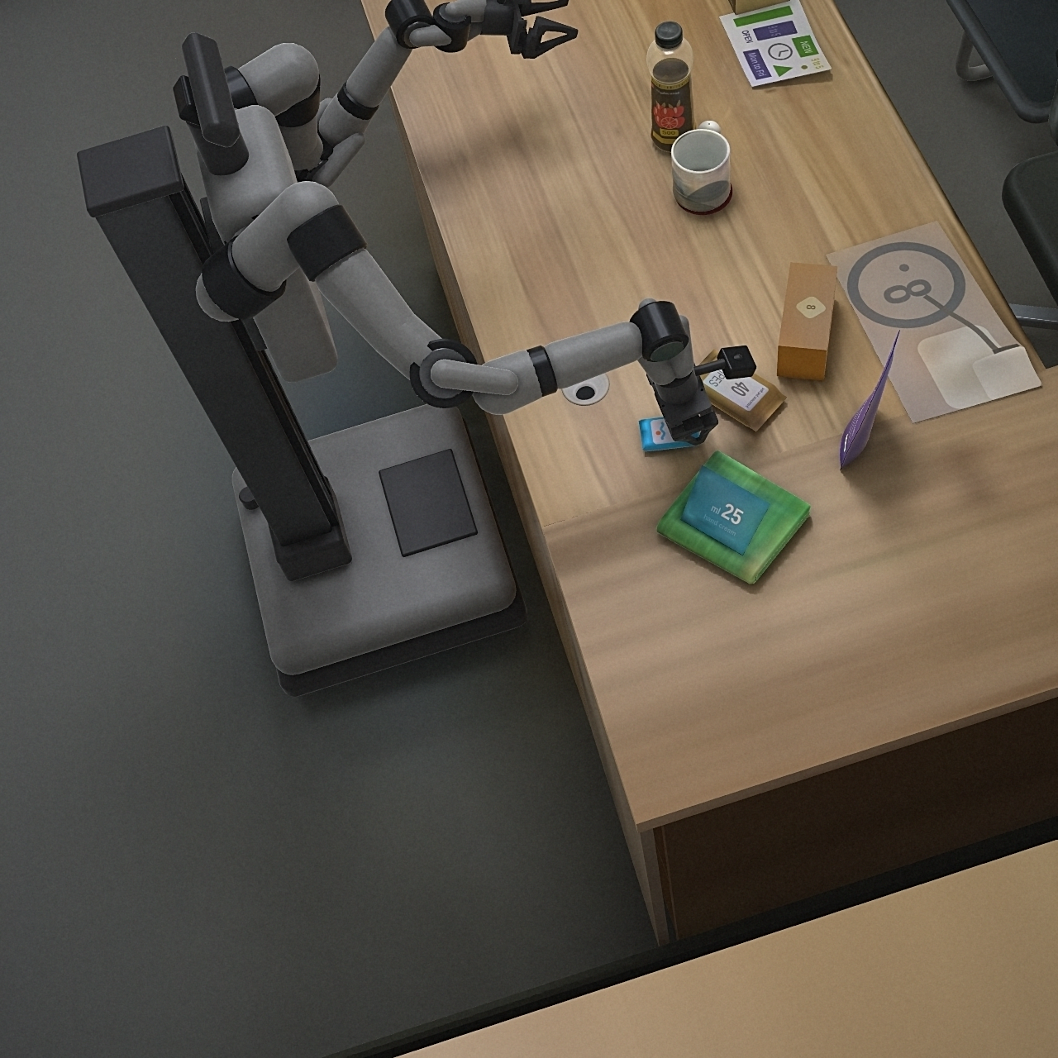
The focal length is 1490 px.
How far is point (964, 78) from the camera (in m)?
3.409
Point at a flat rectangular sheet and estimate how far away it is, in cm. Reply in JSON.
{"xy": [965, 367], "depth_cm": 215.8}
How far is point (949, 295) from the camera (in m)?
2.226
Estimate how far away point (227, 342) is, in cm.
222.1
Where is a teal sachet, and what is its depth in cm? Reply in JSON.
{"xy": [715, 495], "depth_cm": 207.5}
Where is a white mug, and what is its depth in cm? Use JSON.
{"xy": [696, 171], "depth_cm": 227.5}
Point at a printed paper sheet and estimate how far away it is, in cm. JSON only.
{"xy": [778, 30], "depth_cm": 252.2}
